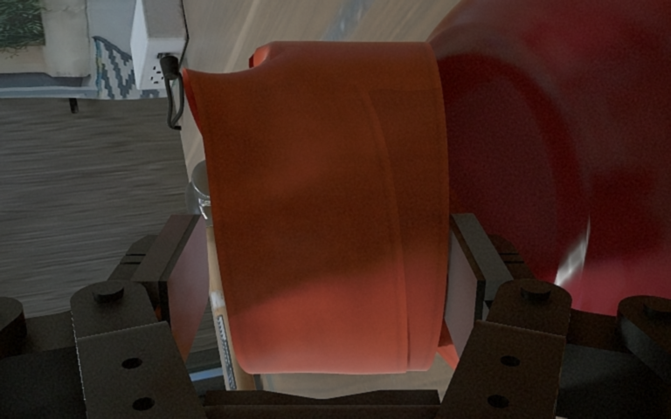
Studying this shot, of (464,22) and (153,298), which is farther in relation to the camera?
(464,22)

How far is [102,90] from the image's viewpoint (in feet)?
3.48

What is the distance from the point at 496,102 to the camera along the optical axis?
0.17m

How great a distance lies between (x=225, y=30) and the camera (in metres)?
0.62

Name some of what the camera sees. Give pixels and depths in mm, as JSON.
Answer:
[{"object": "orange-red cylinder", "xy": [319, 202], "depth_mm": 143}]

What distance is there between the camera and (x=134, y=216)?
204.7cm

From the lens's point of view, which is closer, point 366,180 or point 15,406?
point 15,406

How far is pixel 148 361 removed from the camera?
86mm

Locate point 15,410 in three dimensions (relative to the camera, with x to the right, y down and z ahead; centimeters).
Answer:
(-5.0, 3.2, 10.8)

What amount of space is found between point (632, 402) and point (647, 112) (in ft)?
0.22

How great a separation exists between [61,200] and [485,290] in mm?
2040

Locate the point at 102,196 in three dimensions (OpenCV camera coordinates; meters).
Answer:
(-0.691, -0.038, 2.031)

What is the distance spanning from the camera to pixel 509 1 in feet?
0.58

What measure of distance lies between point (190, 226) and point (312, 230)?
2.6cm

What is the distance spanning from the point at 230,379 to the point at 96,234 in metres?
1.46

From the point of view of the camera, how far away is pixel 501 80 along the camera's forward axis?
0.563 feet

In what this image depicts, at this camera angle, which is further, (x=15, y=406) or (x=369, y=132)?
(x=369, y=132)

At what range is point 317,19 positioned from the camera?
0.42 metres
